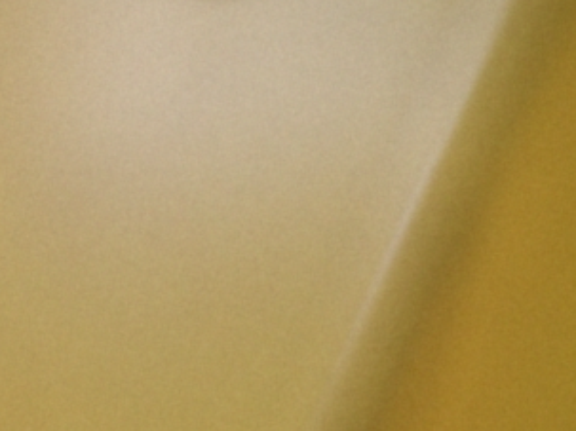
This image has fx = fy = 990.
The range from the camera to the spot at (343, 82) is 15 cm.
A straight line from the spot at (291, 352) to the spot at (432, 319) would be 2 cm long.
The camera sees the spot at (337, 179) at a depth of 15 cm.
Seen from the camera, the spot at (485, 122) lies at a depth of 15 cm.
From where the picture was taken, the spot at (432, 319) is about 15 cm away.
